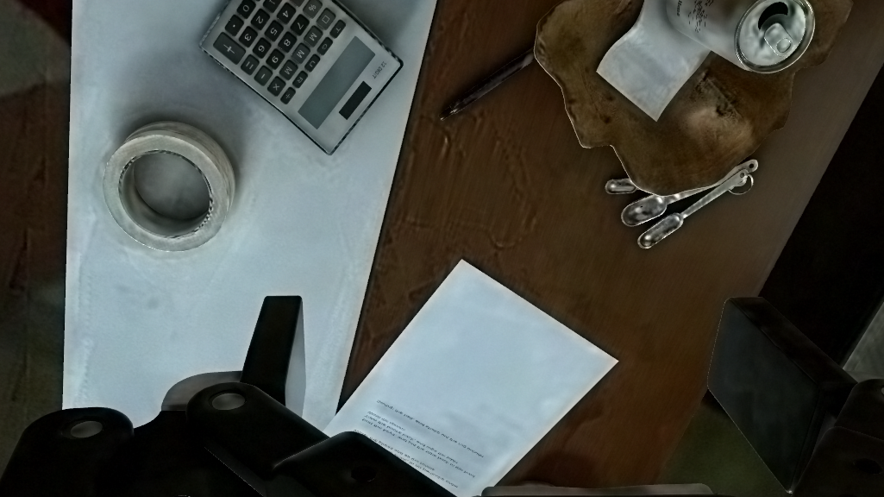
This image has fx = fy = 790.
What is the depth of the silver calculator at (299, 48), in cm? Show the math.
Real span: about 10.5 cm
Edge pixels: (260, 96), (339, 1)
Span in pixels = sqrt((339 - 260)^2 + (96 - 1)^2) = 124 px
Distance = focal length * real span / span in pixels = 790 * 10.5 / 124 = 66.9 cm
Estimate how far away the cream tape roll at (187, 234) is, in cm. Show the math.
Real span: about 10.8 cm
Edge pixels: (110, 156), (226, 214)
Span in pixels = sqrt((226 - 110)^2 + (214 - 156)^2) = 130 px
Distance = focal length * real span / span in pixels = 790 * 10.8 / 130 = 65.6 cm
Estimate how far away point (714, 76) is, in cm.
68.5
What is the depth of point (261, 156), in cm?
72.9
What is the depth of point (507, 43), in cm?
68.4
